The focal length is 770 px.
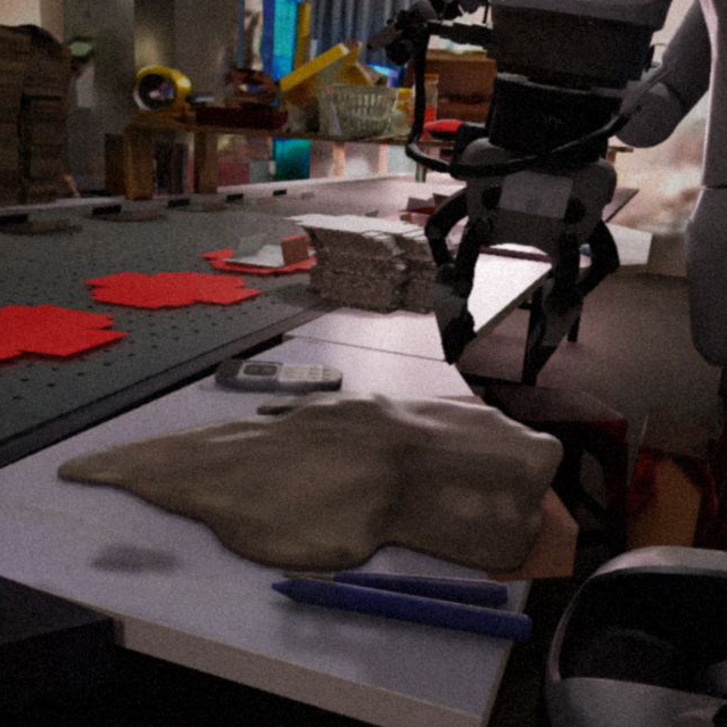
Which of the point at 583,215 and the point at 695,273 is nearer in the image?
the point at 583,215

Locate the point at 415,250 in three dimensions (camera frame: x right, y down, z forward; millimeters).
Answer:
(57, -123, 839)

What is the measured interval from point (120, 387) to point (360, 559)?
0.918 feet

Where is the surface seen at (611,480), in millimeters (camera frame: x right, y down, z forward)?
(479, 227, 1495)

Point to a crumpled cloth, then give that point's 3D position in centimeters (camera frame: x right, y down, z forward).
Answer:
(317,515), at (-2.3, 7.5, 37.9)

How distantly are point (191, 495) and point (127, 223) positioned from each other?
3.688ft

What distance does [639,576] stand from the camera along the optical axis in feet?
3.856

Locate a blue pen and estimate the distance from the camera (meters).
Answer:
(323, 588), 0.310 meters

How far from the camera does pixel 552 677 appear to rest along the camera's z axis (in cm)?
101.7

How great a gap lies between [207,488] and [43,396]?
19.1 centimetres

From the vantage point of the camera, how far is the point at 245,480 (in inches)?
16.07

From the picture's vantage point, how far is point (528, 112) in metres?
0.366

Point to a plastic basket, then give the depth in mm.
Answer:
[378,126], 1602 mm

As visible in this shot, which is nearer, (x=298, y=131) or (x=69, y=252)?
(x=69, y=252)

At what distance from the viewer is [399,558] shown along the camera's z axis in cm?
35.7

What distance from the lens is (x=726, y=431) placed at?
1.790 m

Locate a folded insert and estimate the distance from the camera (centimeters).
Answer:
[262,258], 109.8 centimeters

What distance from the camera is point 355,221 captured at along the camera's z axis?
3.015 ft

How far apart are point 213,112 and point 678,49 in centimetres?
94.8

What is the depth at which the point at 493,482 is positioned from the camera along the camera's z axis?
0.432 meters

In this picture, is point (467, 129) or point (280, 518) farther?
point (467, 129)
